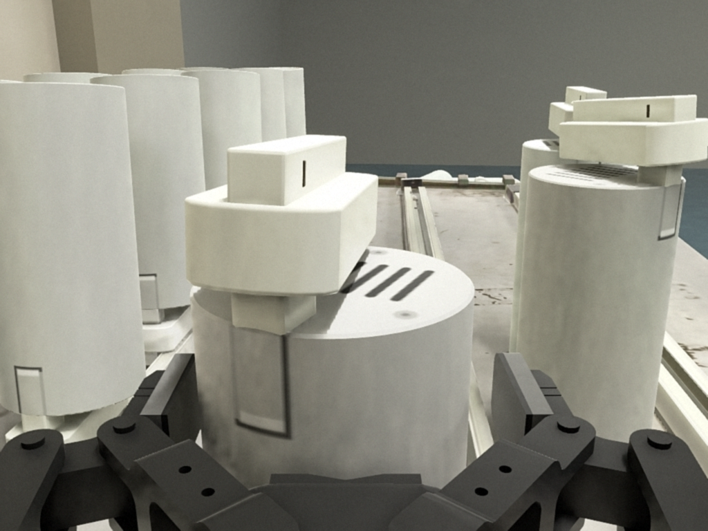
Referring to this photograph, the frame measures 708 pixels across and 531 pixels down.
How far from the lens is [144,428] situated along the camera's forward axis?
0.153 meters

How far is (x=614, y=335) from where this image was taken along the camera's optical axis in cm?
33.2

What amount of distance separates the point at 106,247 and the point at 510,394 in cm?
23.6

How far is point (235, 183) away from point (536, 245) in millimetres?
238

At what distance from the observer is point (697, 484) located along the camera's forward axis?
0.134 meters

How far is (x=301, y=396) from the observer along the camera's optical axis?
0.152 meters

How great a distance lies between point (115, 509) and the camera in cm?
15.2

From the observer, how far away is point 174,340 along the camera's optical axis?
19.33 inches

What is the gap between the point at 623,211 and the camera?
1.030 feet

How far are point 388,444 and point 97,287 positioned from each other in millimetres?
229

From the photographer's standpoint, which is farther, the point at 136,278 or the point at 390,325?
the point at 136,278

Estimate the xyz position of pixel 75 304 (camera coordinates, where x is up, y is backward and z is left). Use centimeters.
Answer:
(-1.9, -33.3, 13.8)

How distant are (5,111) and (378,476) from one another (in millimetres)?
264

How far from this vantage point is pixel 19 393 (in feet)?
1.116

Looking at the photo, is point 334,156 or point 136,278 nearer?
point 334,156

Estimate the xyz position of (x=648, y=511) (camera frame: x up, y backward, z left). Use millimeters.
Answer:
(-54, -147, -64)

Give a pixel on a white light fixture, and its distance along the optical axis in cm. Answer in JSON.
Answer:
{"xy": [599, 292], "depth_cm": 32.7}

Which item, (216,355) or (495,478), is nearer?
(495,478)
